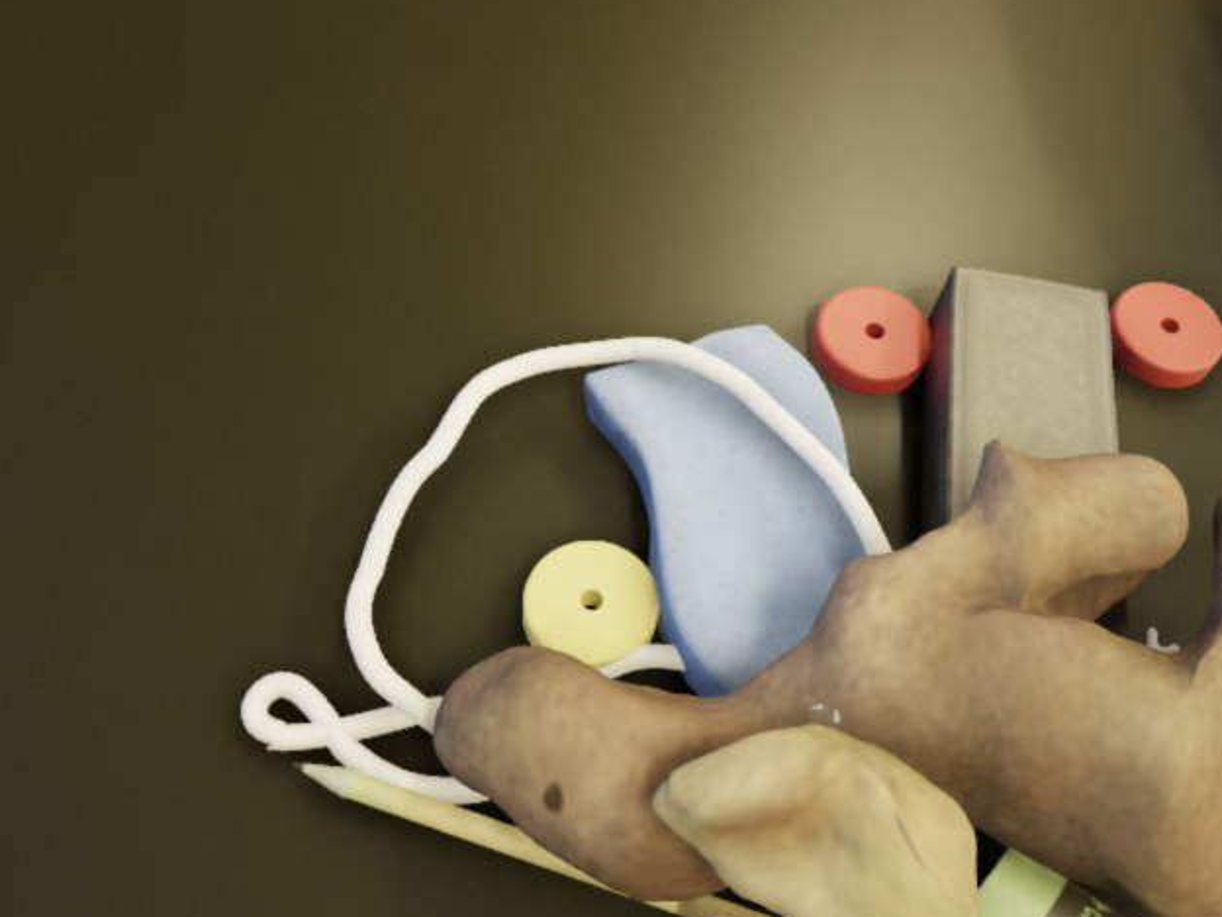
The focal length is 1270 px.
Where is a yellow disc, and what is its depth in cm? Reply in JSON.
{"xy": [596, 582], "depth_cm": 34.6}
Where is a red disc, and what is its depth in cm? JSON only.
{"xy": [858, 320], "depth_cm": 40.3}
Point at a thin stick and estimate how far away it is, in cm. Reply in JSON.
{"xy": [371, 792], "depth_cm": 31.4}
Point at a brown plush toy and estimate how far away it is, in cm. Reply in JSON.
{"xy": [1021, 673], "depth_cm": 27.5}
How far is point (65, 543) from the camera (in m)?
0.35
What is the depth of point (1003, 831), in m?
0.29
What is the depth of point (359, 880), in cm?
31.0
